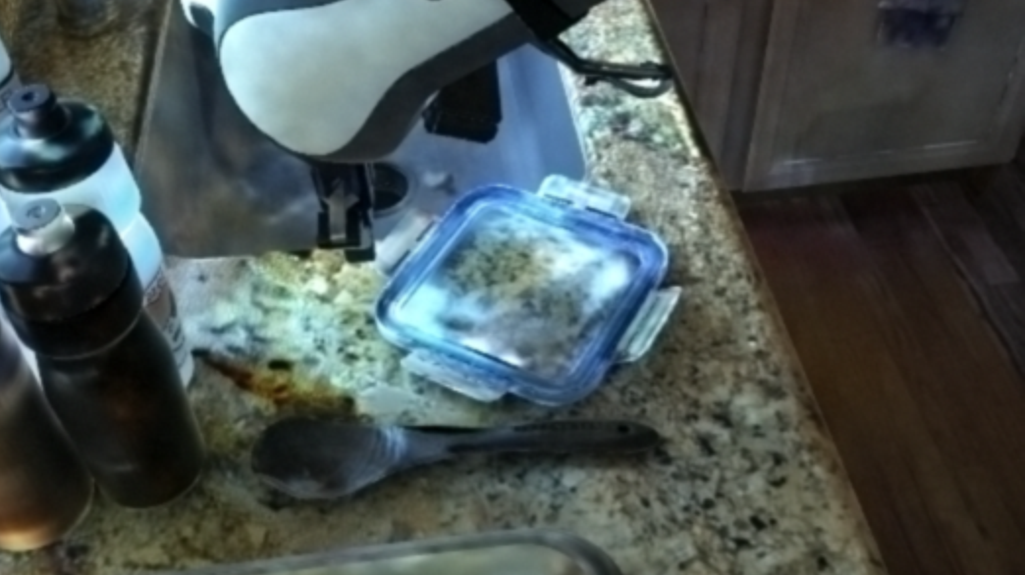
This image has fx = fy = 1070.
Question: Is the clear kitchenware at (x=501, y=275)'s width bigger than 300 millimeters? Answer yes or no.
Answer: No

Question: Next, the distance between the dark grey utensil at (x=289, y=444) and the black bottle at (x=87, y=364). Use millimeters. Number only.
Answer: 164

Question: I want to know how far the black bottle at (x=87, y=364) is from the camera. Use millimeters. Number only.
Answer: 567

